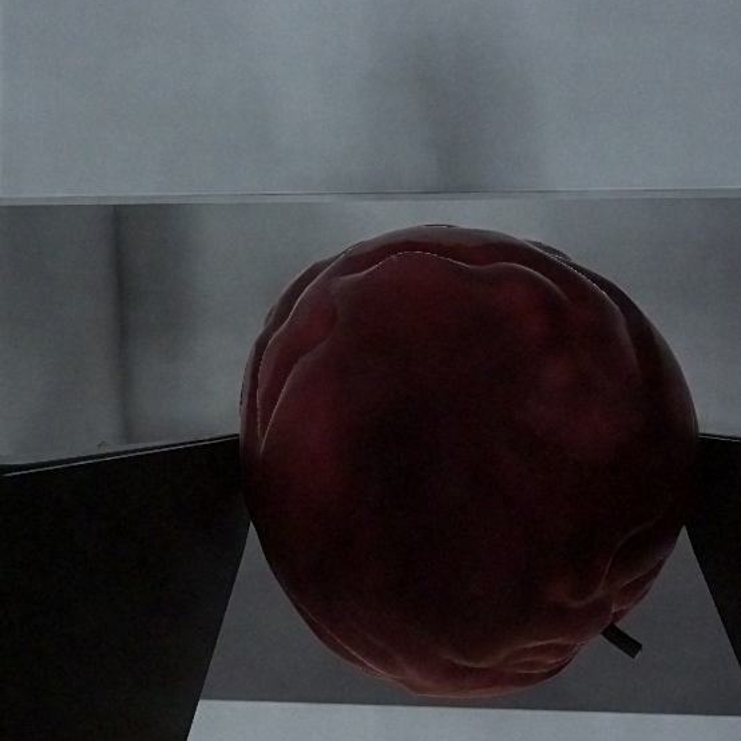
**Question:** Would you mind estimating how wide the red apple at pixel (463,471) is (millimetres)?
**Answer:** 63 millimetres

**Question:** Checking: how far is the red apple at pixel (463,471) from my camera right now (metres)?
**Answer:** 0.086 metres

